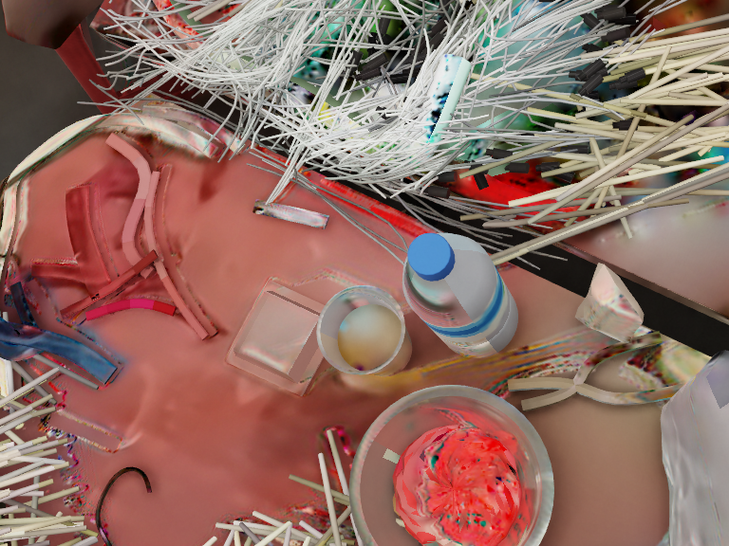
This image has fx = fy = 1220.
Which one is more distant from the lens: the pinkish-white wedge at pixel x=609, y=300 or the cream-white curved strip at pixel x=194, y=139?
Answer: The cream-white curved strip.
What distance separates the bowl at pixel x=388, y=432 from the cream-white curved strip at pixel x=194, y=139?
Answer: 13.3 in.
How much distance lies between the spot at pixel x=235, y=409 and the spot at pixel x=74, y=210, point to point?
Answer: 9.9 in.
Could you tell me how far apart the pinkish-white wedge at pixel x=609, y=300 and the spot at pixel x=498, y=406 really are?
Answer: 4.8 in.
Please determine how far apart the spot at pixel x=34, y=391 and the plastic water bottle at pixel x=478, y=299 are.
Answer: 18.1 in.
90 in — is the bowl at pixel x=388, y=432 closer than that to the camera? (Y/N)
Answer: Y.
